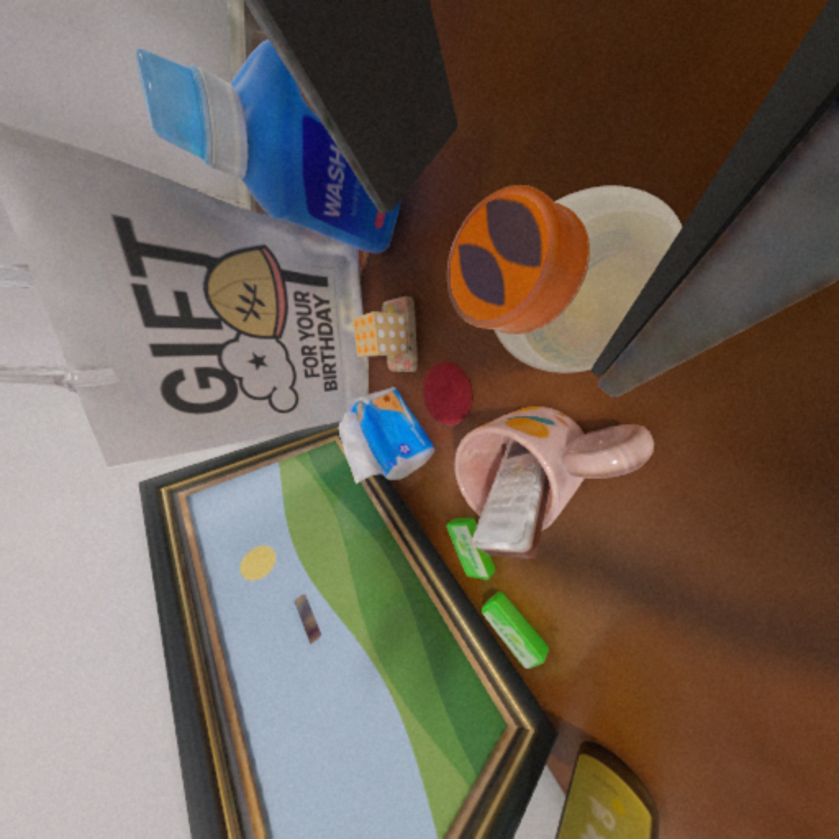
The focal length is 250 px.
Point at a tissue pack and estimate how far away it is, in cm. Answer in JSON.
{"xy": [377, 443], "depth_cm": 36.4}
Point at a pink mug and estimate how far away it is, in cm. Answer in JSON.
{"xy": [608, 449], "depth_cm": 16.2}
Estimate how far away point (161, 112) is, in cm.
19.7
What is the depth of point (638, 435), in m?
0.17
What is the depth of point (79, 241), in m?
0.24
